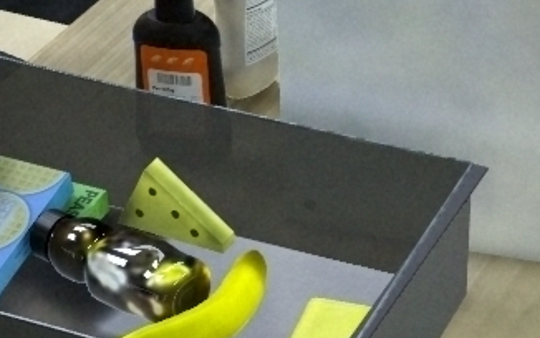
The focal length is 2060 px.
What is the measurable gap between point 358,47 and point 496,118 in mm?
110

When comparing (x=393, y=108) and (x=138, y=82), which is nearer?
(x=393, y=108)

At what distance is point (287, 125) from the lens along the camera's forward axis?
149.1 cm

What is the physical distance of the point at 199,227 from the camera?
1545mm

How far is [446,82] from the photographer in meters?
1.467

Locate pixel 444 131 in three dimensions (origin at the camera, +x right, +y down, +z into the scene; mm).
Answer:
(126, -27, 1490)

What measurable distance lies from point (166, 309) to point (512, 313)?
0.249 metres

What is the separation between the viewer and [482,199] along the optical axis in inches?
59.55

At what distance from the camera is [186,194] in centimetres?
155.0

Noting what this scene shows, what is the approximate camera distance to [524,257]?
1529 mm

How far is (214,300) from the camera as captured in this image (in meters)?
1.446

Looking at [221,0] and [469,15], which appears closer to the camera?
[469,15]

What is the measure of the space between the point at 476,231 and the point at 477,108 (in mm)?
107

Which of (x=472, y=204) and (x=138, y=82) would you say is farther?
(x=138, y=82)

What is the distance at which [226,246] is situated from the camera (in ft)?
5.081

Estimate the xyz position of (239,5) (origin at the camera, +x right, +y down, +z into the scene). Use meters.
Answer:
(-0.025, -0.132, 1.669)

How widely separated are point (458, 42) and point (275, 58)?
311 millimetres
